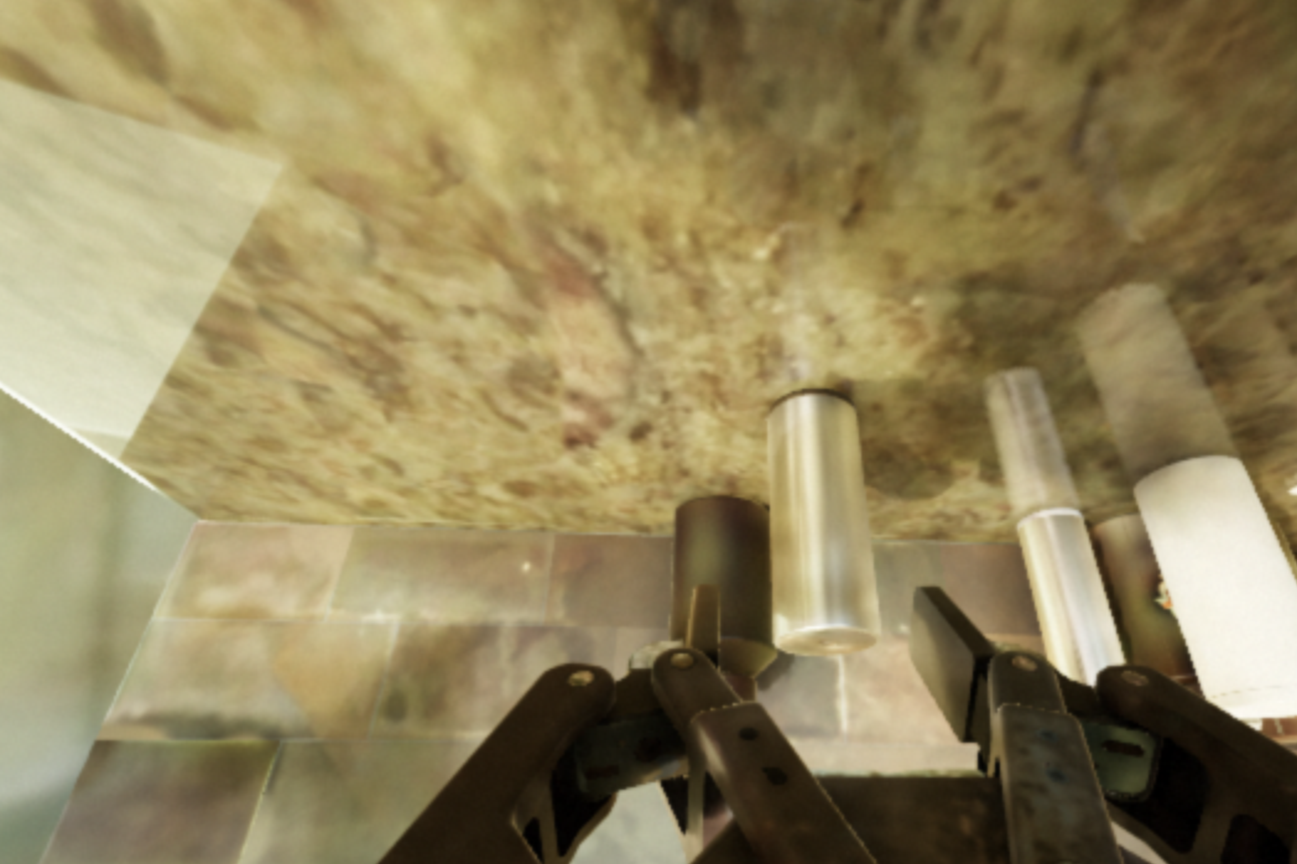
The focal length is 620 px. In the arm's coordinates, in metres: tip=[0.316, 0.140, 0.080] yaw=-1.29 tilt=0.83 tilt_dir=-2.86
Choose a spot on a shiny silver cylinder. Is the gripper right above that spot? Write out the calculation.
Shiny silver cylinder: pixel (825, 535)
Spot straight below the gripper: (799, 396)
Error right in the picture ~ 0.005 m
Error up in the picture ~ 0.005 m (measured in the arm's xy plane; from this camera angle, the point appears below the landing spot)
Picture right, in the arm's axes = (cos(yaw), sin(yaw)) = (cos(-1.29), sin(-1.29)) = (0.277, -0.961)
Picture up, in the arm's axes = (-sin(yaw), cos(yaw)) = (0.961, 0.277)
Move = error right * picture right + error up * picture up = 0.005 * (0.277, -0.961) + 0.005 * (0.961, 0.277) = (0.006, -0.003) m
Goal = tip + move = (0.316, 0.140) + (0.006, -0.003) = (0.322, 0.137) m
Distance to move = sqrt(0.006**2 + (-0.003)**2) = 0.007 m
Lined up (within 0.02 m)? 0.007 < 0.02, so yes
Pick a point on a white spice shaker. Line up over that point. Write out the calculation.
White spice shaker: pixel (1228, 545)
Spot straight below the gripper: (799, 396)
Error right in the picture ~ 0.158 m
Error up in the picture ~ -0.034 m
Picture right, in the arm's axes = (cos(yaw), sin(yaw)) = (cos(-1.29), sin(-1.29)) = (0.277, -0.961)
Picture up, in the arm's axes = (-sin(yaw), cos(yaw)) = (0.961, 0.277)
Move = error right * picture right + error up * picture up = 0.158 * (0.277, -0.961) + (-0.034) * (0.961, 0.277) = (0.011, -0.161) m
Goal = tip + move = (0.316, 0.140) + (0.011, -0.161) = (0.327, -0.021) m
Distance to move = sqrt(0.011**2 + (-0.161)**2) = 0.161 m
Already lined up (within 0.02 m)? 0.161 >= 0.02, so no
